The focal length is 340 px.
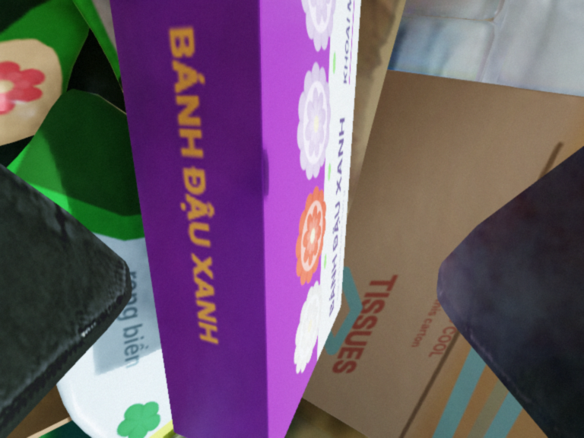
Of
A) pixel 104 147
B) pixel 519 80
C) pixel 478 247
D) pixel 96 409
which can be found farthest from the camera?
pixel 519 80

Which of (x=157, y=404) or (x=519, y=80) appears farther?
(x=519, y=80)

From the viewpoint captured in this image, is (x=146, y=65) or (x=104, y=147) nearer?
(x=146, y=65)

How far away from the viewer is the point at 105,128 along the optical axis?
0.15 metres

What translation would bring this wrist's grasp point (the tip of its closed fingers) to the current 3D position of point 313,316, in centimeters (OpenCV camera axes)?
(1.5, 4.4, 9.3)

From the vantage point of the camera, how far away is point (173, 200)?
119mm

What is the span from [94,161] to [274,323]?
10.5cm

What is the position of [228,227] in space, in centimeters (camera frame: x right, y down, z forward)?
(-2.1, 0.3, 11.4)

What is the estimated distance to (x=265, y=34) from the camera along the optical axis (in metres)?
0.09

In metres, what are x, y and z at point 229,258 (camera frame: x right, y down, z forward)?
(-0.022, 0.014, 0.119)

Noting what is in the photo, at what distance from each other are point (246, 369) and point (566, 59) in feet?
0.99

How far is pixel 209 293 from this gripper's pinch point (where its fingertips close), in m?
0.05

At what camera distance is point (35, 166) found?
13.1 centimetres

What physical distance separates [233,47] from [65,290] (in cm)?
7.3

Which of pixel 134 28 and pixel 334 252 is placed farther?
pixel 334 252

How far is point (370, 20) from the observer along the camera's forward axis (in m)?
0.23

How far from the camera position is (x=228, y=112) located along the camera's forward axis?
0.10 metres

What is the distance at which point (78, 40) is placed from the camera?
0.15m

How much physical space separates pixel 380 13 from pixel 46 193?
0.23 meters

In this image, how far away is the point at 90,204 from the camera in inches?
5.87

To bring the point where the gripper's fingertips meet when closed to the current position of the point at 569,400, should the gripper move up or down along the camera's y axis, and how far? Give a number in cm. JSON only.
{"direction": "down", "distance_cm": 1.8}

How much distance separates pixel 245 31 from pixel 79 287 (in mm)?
76

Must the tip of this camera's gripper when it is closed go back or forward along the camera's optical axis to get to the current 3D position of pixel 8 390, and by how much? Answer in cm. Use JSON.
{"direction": "back", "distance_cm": 3.7}

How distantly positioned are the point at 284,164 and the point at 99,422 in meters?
0.18

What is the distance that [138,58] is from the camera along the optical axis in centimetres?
10.6

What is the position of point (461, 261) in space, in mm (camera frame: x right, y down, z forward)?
(40, 10, 81)

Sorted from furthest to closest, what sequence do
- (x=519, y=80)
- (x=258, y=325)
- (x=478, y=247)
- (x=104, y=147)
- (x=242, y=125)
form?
(x=519, y=80)
(x=104, y=147)
(x=258, y=325)
(x=242, y=125)
(x=478, y=247)
